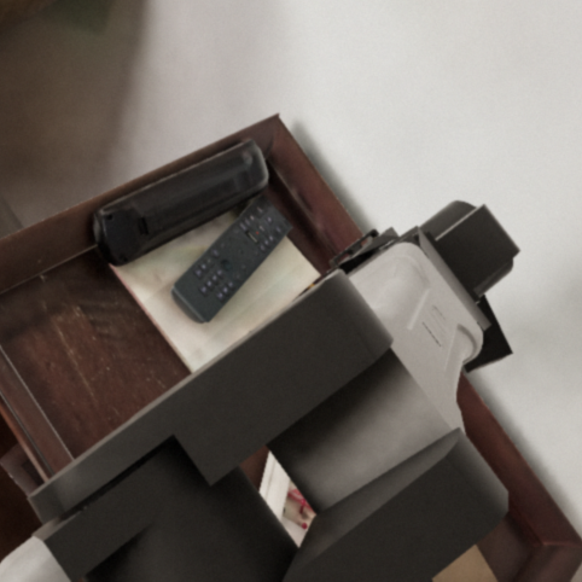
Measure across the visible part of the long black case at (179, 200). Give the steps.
True span ~ 5.1 cm
Endpoints: (168, 176), (194, 229)
Span in pixels = sqrt((194 - 168)**2 + (229 - 176)**2) = 59 px
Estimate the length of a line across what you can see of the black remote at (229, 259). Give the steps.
True span ~ 4.3 cm
Endpoints: (212, 243), (248, 277)
Span in pixels = sqrt((248 - 212)**2 + (277 - 243)**2) = 50 px
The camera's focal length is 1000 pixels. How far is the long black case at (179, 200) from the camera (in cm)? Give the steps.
Distance = focal length * true span / span in pixels = 1000 * 5.1 / 59 = 86.4 cm
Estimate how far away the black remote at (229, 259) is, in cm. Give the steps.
Distance = focal length * true span / span in pixels = 1000 * 4.3 / 50 = 86.0 cm
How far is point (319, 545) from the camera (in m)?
0.30
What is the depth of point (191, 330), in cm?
81.9
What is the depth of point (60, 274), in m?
0.78
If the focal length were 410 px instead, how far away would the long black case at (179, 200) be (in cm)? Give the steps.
Distance = focal length * true span / span in pixels = 410 * 5.1 / 59 = 35.4 cm
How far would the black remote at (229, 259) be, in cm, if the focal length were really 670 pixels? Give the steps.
Distance = focal length * true span / span in pixels = 670 * 4.3 / 50 = 57.6 cm
